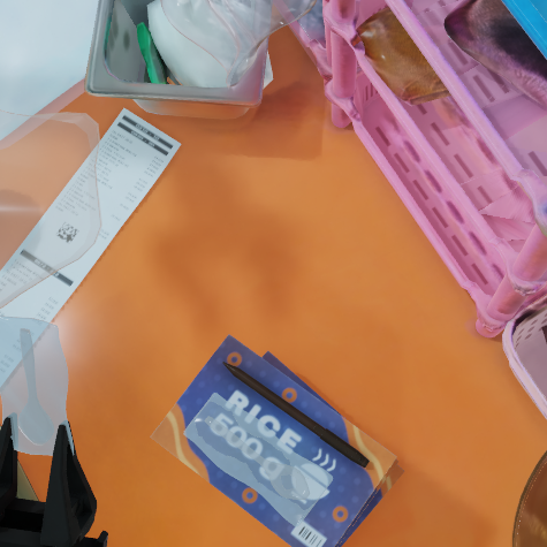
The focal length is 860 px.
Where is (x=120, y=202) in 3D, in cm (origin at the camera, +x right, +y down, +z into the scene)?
(-16.3, -7.5, 93.5)

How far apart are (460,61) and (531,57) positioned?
53 millimetres

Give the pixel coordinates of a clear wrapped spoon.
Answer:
[16,364]

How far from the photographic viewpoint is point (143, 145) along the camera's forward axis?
95.1cm

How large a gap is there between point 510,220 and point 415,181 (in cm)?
17.8

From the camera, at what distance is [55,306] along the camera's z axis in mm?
909

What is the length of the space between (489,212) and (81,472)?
1.326ft

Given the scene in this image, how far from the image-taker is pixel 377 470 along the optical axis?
67.8 cm

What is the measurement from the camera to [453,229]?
888mm

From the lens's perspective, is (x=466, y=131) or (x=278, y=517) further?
(x=466, y=131)

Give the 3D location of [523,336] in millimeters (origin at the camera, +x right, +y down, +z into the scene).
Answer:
(243, 62, 824)

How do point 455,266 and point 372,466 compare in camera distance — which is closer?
point 372,466

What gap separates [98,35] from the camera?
2.914ft

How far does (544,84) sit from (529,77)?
1.2cm

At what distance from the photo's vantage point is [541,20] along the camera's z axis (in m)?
0.45

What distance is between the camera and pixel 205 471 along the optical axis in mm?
690

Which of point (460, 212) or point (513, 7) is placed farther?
point (460, 212)

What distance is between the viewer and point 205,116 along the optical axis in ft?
3.09
